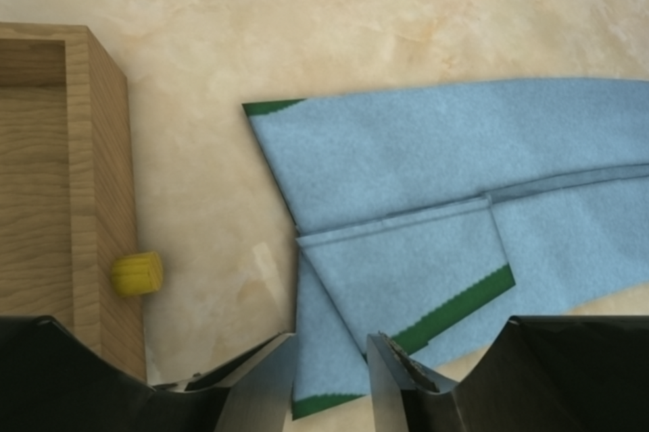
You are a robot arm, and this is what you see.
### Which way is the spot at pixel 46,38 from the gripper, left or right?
left

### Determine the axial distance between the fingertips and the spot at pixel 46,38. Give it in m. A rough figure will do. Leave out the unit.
0.06

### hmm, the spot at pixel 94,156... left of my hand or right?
left

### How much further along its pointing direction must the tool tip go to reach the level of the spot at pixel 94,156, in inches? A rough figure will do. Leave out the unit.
1

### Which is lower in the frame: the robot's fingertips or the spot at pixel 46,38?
the robot's fingertips

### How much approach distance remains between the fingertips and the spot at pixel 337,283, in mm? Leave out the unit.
32

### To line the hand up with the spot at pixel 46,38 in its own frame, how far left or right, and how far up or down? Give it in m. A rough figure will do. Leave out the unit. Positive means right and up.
(-0.12, 0.11)

